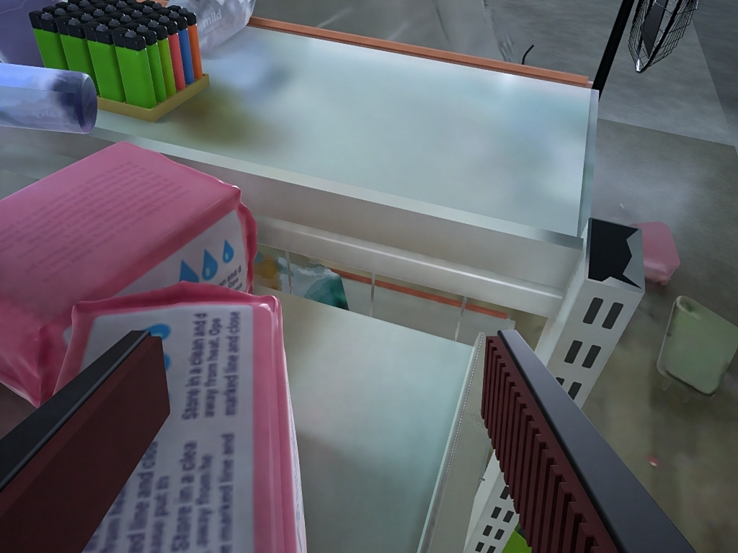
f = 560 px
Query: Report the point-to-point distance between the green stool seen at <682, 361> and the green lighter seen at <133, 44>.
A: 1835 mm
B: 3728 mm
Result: A
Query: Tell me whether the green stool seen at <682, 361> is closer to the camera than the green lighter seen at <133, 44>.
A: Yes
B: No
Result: B
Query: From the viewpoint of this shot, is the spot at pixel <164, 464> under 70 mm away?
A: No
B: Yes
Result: A
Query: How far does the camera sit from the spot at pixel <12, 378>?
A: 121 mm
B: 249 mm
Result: B
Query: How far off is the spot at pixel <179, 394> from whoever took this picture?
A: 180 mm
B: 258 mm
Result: A
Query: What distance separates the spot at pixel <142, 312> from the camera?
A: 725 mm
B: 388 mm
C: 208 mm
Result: C
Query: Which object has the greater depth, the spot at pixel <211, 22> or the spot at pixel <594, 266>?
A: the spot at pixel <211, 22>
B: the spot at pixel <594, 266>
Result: A
